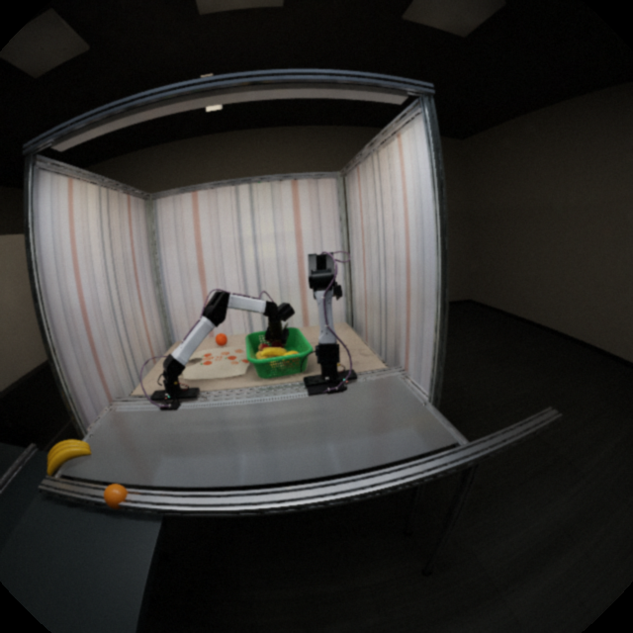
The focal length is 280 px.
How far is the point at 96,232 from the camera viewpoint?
932 mm

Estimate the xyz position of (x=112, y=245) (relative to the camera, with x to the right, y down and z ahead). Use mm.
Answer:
(-962, -333, 1072)

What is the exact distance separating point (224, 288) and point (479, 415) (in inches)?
81.01

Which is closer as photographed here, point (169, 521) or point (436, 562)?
point (436, 562)

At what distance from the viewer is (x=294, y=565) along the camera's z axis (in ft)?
3.061

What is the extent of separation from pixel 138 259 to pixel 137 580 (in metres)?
1.495

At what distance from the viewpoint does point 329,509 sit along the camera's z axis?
125.8cm

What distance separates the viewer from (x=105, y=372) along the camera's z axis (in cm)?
94.5

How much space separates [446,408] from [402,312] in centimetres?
137.9

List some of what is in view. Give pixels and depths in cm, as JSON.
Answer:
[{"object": "bananas", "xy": [65, 455], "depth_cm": 53.0}]

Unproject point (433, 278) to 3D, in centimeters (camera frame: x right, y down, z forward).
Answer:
(36.4, -11.8, 82.7)

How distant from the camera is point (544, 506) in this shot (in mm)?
925

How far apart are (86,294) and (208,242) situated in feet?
2.832

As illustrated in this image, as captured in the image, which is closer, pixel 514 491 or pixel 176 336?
pixel 514 491

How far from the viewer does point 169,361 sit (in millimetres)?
937

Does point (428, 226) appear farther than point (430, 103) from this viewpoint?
Yes

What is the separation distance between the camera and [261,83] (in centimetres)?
54.2

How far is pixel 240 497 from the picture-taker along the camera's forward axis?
0.541 metres
